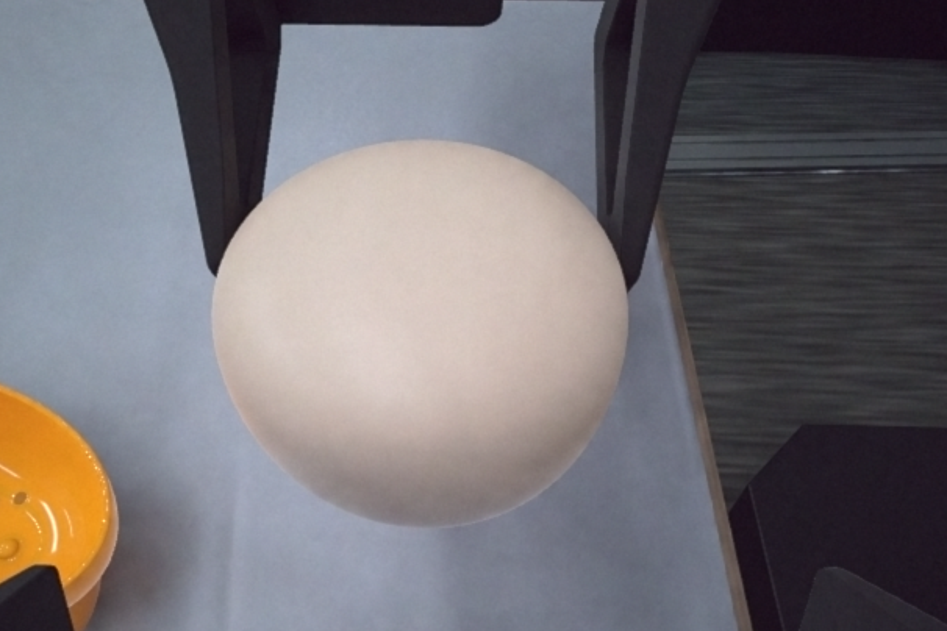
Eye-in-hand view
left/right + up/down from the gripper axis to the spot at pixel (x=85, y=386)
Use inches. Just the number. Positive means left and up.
5.5, -3.2
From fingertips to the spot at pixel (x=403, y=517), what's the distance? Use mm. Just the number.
20
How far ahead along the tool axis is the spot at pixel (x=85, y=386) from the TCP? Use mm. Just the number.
204
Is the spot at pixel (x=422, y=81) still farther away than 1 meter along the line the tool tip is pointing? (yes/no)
No
